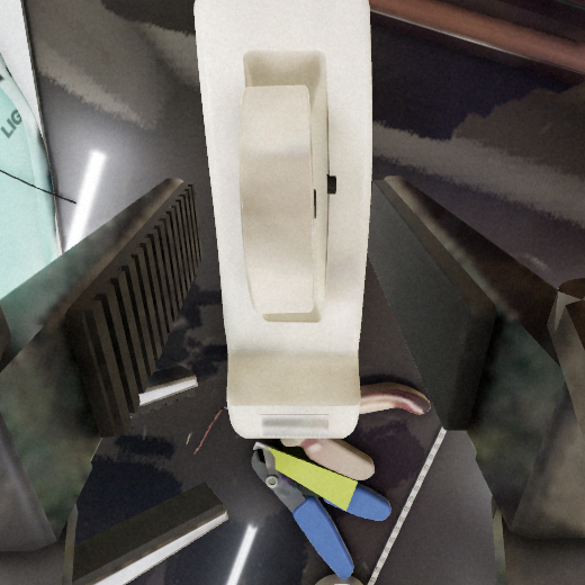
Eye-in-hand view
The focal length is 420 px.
Of the point at x=230, y=110 and the white led strip near x=434, y=446, the one in front from the camera's view is the point at x=230, y=110.
The nearer to the camera, of the point at x=221, y=214 and the point at x=105, y=16, is the point at x=221, y=214.
The range from the camera to the point at x=231, y=84 is 159 mm.
The distance between the lens and the point at x=438, y=230 is 69 mm.
